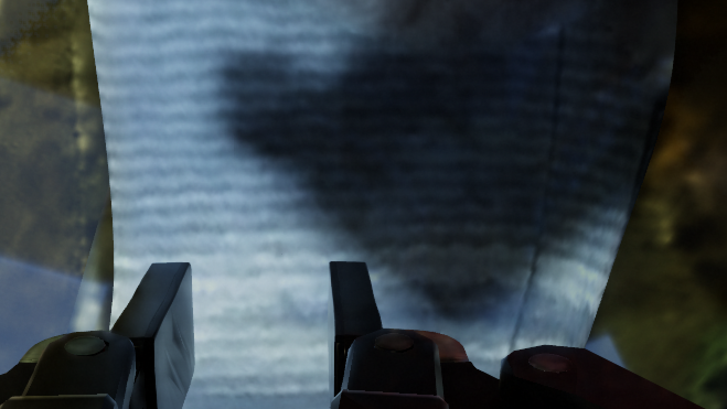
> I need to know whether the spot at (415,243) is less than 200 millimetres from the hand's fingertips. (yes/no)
Yes
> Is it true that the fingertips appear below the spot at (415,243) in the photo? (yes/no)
Yes
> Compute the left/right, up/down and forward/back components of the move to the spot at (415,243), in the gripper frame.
43 millimetres to the right, then 16 millimetres down, then 104 millimetres forward
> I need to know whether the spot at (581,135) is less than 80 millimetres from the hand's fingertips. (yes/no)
No
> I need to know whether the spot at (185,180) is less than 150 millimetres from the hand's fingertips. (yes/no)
Yes
